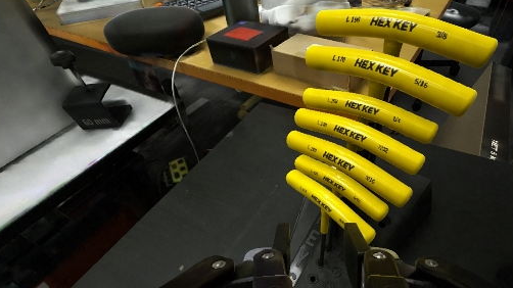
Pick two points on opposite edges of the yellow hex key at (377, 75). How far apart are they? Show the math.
Actual span ~ 12.7 cm
Opposite edges: (305, 53), (471, 104)
Span in the image = sqrt((471 - 305)**2 + (104 - 53)**2) = 174 px
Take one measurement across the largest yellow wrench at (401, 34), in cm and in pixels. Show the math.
Actual span ~ 12.7 cm
Opposite edges: (315, 22), (496, 47)
Span in the image = sqrt((496 - 315)**2 + (47 - 22)**2) = 183 px
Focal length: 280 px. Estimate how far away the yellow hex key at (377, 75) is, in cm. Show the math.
Distance = focal length * actual span / span in the image = 280 * 12.7 / 174 = 20.4 cm
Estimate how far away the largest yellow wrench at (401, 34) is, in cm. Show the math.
Distance = focal length * actual span / span in the image = 280 * 12.7 / 183 = 19.4 cm
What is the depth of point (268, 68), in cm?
54.6
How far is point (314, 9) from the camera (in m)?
0.508
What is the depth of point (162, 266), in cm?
29.7
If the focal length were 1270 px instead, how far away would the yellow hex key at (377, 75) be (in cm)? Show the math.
Distance = focal length * actual span / span in the image = 1270 * 12.7 / 174 = 92.7 cm
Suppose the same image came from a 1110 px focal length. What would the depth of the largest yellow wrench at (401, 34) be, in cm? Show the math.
Distance = focal length * actual span / span in the image = 1110 * 12.7 / 183 = 77.0 cm
